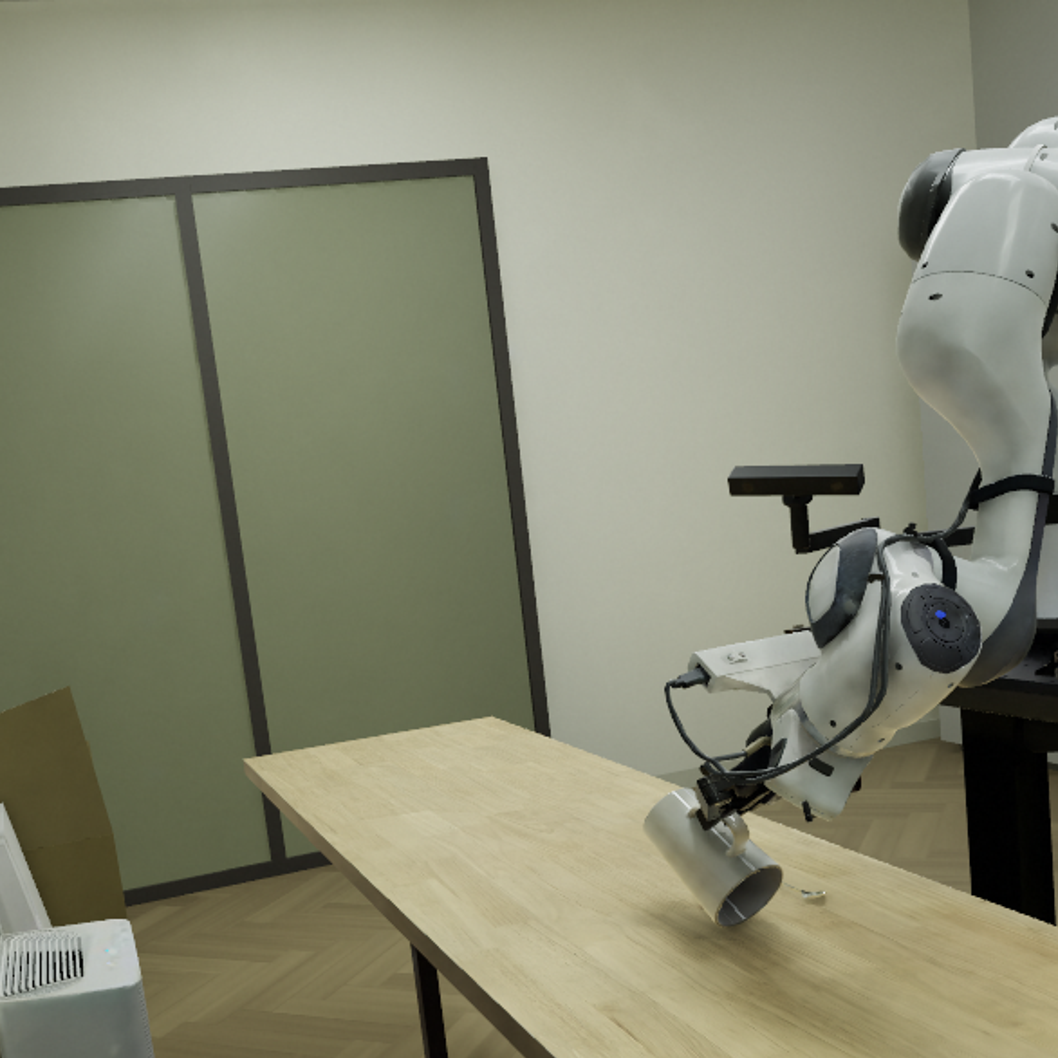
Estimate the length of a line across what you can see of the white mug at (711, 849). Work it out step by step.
Real size ≈ 14.7 cm
Opposite edges: (667, 794), (760, 910)
Size in the image = √((760 - 667)² + (910 - 794)²) = 149 px
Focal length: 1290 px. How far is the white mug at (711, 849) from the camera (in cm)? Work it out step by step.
Depth = focal length · real size / size in the image = 1290 · 14.7 / 149 = 127.3 cm
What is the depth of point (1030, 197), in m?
1.052
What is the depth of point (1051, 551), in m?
1.443
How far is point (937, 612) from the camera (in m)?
0.980
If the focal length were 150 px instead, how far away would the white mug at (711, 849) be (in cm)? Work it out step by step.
Depth = focal length · real size / size in the image = 150 · 14.7 / 149 = 14.8 cm
